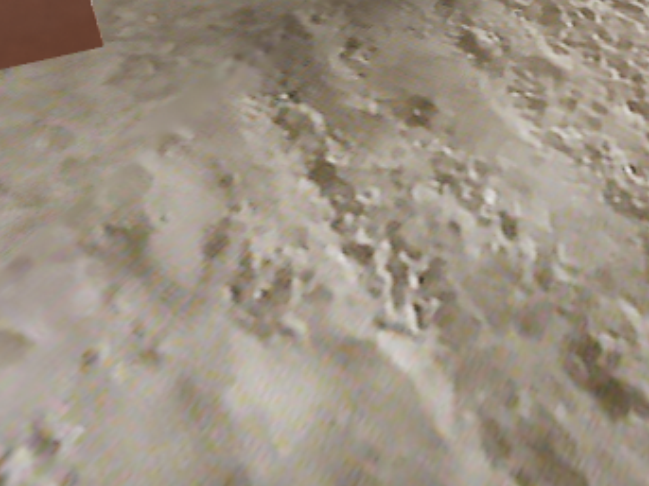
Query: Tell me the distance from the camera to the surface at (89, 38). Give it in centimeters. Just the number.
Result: 18.8
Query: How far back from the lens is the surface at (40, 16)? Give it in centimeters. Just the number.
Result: 18.0
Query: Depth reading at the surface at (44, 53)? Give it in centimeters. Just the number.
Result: 18.7
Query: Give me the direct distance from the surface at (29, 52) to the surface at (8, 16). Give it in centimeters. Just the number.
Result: 1.0
